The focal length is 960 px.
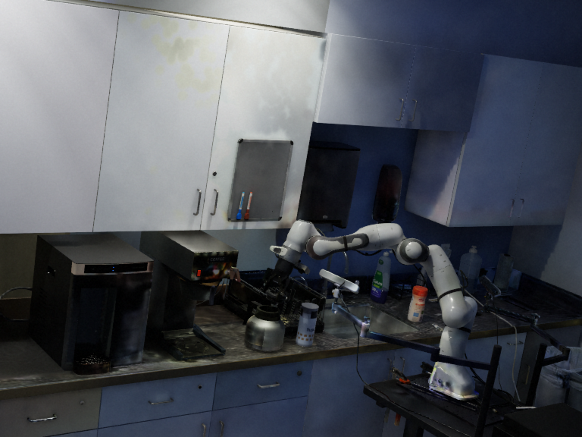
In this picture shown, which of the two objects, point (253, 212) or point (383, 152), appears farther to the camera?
point (383, 152)

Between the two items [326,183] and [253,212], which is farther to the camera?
[326,183]

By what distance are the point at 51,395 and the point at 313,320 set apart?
3.929 feet

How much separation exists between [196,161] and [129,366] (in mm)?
848

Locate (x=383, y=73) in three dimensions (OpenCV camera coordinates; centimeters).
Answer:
(41.0, -64.6, 429.2)

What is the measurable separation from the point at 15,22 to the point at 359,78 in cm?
155.5

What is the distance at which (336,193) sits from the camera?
450.2cm

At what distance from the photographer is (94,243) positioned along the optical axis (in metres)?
3.731

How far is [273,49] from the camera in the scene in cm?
393.9

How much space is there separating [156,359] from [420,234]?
197.3 cm

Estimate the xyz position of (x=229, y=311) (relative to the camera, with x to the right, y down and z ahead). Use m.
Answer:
(-0.282, 0.429, 4.462)

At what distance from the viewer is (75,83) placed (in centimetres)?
346.5

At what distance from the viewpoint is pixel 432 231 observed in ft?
17.325

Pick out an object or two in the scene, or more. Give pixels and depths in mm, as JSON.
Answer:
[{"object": "wall cupboard door", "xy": [267, 152], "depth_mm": 4053}, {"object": "drawer", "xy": [234, 390], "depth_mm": 3929}]

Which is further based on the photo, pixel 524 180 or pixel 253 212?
pixel 524 180

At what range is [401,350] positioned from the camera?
4.471 meters

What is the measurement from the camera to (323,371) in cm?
420.7

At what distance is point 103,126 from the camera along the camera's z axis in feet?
11.738
